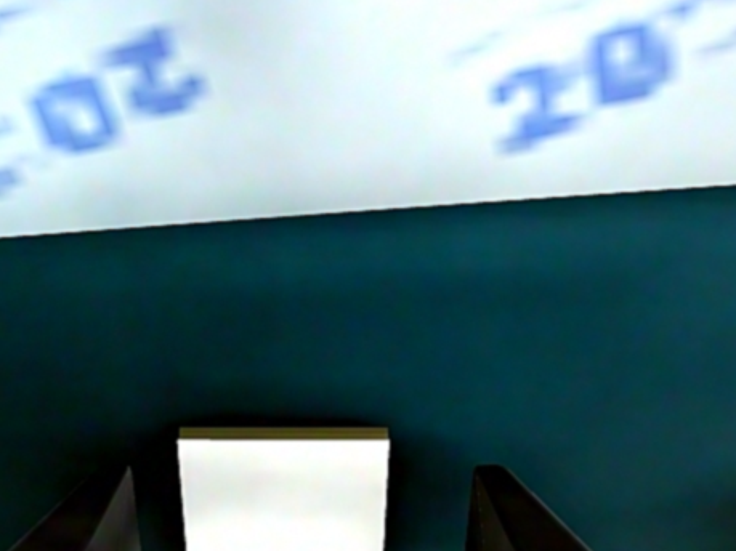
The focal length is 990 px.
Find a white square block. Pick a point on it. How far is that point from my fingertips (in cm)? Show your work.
Where the fingertips would meet: pixel (302, 511), depth ≈ 10.0 cm
White square block: pixel (247, 535), depth ≈ 10.2 cm
Ahead = object depth - fingertip depth = 10.2 - 10.0 = 0.2 cm
Right of the fingertips ≈ -0.6 cm
Down from the fingertips ≈ 0.3 cm
Distance = √(ahead² + right² + down²) = √(0.2² + (-0.6)² + 0.3²) = 0.7 cm
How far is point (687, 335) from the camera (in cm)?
9.4
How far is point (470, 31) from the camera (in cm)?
7.3
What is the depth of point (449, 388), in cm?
9.7
